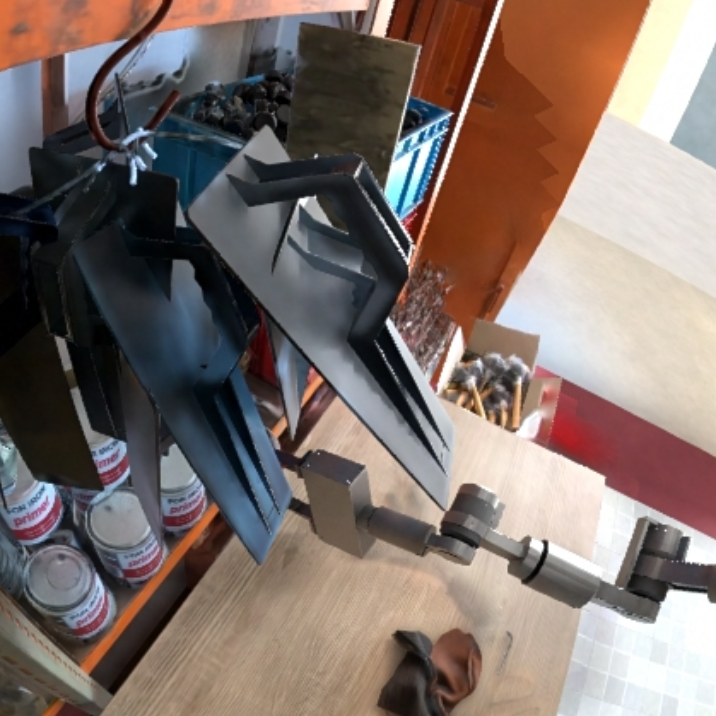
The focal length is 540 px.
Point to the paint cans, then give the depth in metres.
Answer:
[46,581], 0.562 metres

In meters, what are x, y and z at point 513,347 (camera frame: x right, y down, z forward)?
(0.529, -0.032, 1.776)

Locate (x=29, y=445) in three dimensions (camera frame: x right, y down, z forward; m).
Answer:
(-0.331, 0.092, 0.469)

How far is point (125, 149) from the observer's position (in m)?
0.289

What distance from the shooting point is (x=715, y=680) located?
4.728ft

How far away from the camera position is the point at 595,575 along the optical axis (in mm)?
647

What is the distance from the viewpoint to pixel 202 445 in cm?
38.5

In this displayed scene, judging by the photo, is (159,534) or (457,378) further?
(457,378)

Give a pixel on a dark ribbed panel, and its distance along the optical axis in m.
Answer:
(234, 453), 0.407 m

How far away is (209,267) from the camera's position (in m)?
0.320

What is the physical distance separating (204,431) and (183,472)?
1.259 feet

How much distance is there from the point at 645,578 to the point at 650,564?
0.84 inches

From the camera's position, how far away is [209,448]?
1.286 feet

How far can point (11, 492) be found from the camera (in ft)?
1.721

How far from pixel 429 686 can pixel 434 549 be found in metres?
0.227

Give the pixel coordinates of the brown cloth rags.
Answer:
[436, 672]

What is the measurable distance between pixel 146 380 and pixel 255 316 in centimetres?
8.5

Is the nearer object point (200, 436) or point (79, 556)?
point (200, 436)

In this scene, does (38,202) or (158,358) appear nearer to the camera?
(38,202)

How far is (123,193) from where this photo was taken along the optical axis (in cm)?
30.9
